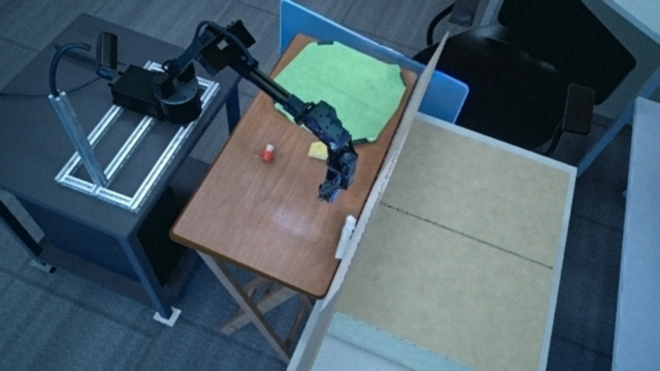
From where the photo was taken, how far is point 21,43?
7.218ft

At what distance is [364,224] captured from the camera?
3.009 feet

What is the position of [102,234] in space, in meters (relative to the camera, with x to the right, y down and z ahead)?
(-0.561, 0.120, 1.300)

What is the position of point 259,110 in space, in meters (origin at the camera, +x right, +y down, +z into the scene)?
(-0.161, -0.173, 1.213)

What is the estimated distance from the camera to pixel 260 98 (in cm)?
123.3

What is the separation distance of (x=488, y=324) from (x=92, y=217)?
81.0cm

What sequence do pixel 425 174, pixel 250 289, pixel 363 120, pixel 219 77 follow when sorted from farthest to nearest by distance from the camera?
pixel 250 289 > pixel 219 77 > pixel 363 120 > pixel 425 174

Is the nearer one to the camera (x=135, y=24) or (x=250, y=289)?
(x=250, y=289)

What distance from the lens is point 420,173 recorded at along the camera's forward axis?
112.7cm

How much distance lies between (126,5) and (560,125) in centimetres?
191.8

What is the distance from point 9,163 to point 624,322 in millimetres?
1457

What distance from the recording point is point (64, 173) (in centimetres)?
112.5

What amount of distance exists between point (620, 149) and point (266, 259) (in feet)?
5.840

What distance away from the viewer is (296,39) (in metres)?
1.352

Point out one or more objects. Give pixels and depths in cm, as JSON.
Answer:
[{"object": "flattened carton", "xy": [321, 326], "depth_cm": 83.6}]

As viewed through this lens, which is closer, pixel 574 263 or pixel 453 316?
pixel 453 316

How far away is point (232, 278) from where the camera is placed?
3.851 ft

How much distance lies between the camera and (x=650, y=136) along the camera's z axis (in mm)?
1605
